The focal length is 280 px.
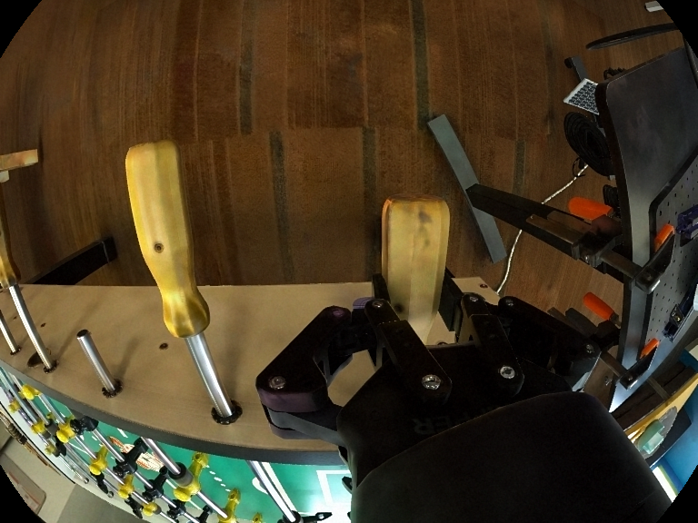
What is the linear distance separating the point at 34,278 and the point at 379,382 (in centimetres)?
126.2

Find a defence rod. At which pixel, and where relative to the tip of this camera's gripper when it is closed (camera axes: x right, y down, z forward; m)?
[164, 232], offset (-0.140, -0.031, -0.043)

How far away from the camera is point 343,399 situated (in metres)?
0.227

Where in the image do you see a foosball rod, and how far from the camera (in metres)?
[417,243], 0.134 metres

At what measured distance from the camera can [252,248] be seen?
39.49 inches

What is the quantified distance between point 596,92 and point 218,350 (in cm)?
47.8

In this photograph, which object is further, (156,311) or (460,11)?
(460,11)

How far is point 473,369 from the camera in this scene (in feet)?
0.277

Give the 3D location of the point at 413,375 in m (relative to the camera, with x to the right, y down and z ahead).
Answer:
(0.019, 0.034, 0.077)

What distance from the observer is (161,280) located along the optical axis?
141 mm

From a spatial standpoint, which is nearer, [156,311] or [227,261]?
[156,311]

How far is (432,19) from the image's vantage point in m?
0.696

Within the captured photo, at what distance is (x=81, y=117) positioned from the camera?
72.5 cm

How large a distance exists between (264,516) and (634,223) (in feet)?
3.162

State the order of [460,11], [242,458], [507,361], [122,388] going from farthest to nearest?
[460,11] → [122,388] → [242,458] → [507,361]

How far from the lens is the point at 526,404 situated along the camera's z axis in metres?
0.039

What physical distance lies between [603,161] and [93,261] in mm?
1599

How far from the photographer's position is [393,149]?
886mm

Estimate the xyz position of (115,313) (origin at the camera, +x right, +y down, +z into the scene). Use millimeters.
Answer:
(-391, 88, 346)
